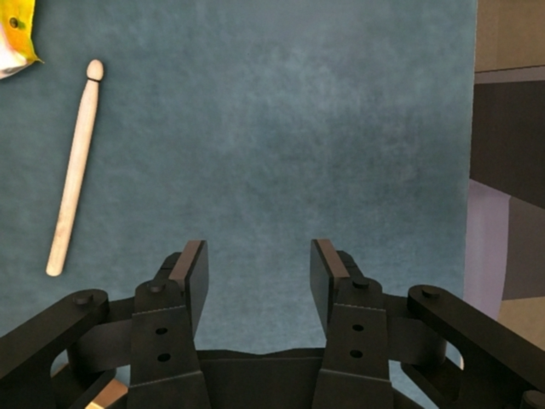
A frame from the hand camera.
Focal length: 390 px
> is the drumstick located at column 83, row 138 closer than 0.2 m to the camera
no
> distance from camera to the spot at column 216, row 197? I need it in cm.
42.2 cm
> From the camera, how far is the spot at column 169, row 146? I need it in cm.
40.7 cm
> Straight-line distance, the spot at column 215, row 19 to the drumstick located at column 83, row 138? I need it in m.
0.176 m
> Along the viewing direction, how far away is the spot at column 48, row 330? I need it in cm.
9.0 cm
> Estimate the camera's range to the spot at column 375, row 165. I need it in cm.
41.5 cm
